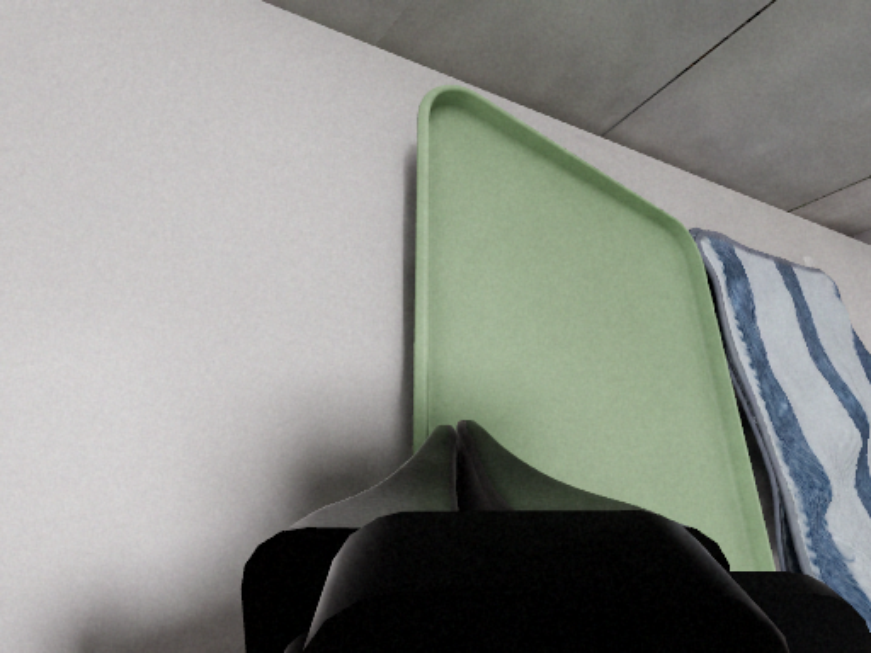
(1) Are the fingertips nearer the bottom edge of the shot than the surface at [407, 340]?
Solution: Yes.
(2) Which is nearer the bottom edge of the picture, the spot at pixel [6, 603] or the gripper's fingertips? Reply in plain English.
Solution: The spot at pixel [6, 603] is nearer the bottom of the picture than the gripper's fingertips.
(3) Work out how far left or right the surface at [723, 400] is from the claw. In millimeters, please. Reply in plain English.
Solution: Probably 200 millimeters right.
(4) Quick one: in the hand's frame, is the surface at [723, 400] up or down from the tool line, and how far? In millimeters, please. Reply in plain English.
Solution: Move the gripper 47 millimeters down.
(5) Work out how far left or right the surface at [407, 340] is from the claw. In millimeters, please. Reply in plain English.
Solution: Probably 18 millimeters left.
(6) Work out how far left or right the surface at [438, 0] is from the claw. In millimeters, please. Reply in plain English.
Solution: Probably 4 millimeters left.
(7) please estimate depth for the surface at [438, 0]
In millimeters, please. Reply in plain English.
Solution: The depth is 223 millimeters.
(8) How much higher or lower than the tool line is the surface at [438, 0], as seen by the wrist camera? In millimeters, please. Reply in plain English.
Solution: Go 191 millimeters up.
